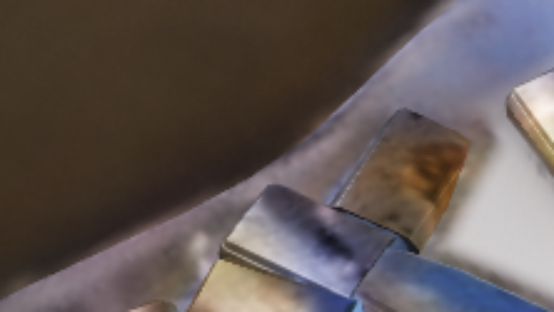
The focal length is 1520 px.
The distance from the camera to the spot at pixel (245, 138) comes out to 19.3 centimetres.
Along the camera's viewing axis, the spot at pixel (325, 123) is 19.6 centimetres out.
The distance from the camera to the spot at pixel (255, 36) is 18.4 centimetres.
The Euclidean distance from the spot at pixel (98, 21) to the spot at pixel (293, 111) measures 3.2 centimetres.
The camera is separated from the spot at pixel (293, 111) by 19.4 centimetres.
In this image, the depth of the spot at pixel (98, 21) is roughly 17.2 centimetres.
